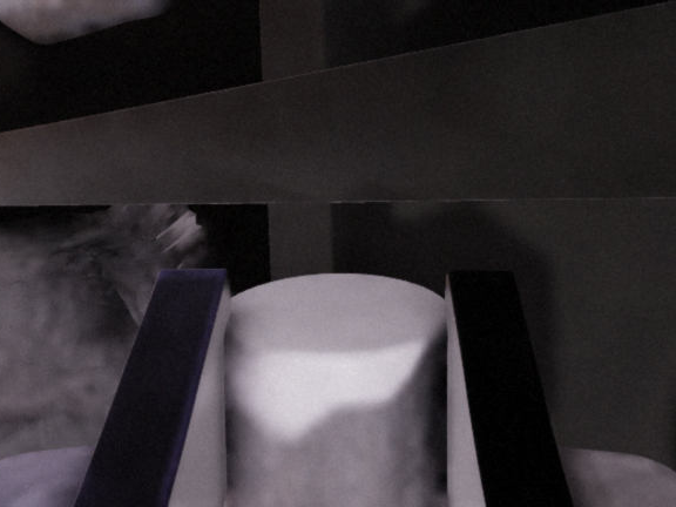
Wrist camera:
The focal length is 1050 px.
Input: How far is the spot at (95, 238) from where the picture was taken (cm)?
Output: Around 34.7 centimetres
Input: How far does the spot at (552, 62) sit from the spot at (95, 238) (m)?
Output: Around 0.251 metres
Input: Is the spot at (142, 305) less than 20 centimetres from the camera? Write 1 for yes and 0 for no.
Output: 0
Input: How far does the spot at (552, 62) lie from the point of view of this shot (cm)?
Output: Around 12.0 centimetres
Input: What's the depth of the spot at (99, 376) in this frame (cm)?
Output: Around 32.0 centimetres
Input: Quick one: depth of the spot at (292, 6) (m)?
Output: Around 0.165 metres
